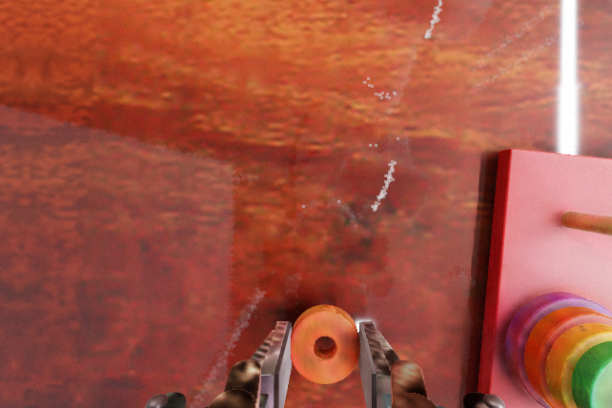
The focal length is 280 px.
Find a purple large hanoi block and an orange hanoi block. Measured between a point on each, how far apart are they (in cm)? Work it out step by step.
Purple large hanoi block: pixel (522, 333), depth: about 12.5 cm
Orange hanoi block: pixel (343, 359), depth: about 11.9 cm
Difference across the image: about 8.0 cm
Depth difference = 12.5 - 11.9 = 0.6 cm
Total distance = sqrt(difference across the image^2 + depth difference^2) = sqrt(8.0^2 + 0.6^2) = 8.0 cm
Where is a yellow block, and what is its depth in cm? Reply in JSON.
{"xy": [569, 357], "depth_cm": 10.8}
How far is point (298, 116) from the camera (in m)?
0.147
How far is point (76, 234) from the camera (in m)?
0.145
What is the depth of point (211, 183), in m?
0.146
